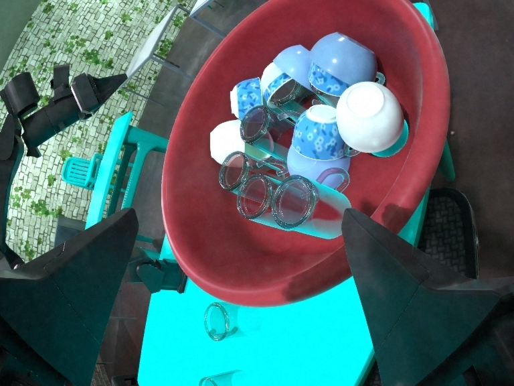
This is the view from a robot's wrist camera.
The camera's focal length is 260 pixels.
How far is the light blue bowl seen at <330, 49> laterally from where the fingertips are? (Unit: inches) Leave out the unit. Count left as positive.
-4
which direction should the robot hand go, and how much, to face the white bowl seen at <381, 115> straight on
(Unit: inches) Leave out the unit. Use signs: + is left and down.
(-5, -1)
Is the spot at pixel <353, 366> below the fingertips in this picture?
yes
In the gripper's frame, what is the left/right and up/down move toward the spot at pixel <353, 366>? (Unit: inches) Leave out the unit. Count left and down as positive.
(-5, +10)
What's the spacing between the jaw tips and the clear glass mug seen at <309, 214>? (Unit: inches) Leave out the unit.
7
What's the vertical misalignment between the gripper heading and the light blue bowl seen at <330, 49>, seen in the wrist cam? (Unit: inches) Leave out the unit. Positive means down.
-3
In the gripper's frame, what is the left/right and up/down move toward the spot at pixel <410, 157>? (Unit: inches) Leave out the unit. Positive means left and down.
(-4, +0)
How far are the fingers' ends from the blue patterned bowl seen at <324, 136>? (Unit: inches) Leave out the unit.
9
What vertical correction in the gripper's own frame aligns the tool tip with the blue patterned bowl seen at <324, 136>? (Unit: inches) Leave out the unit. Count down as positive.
+1
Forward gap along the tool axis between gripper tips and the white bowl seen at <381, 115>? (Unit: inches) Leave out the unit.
6
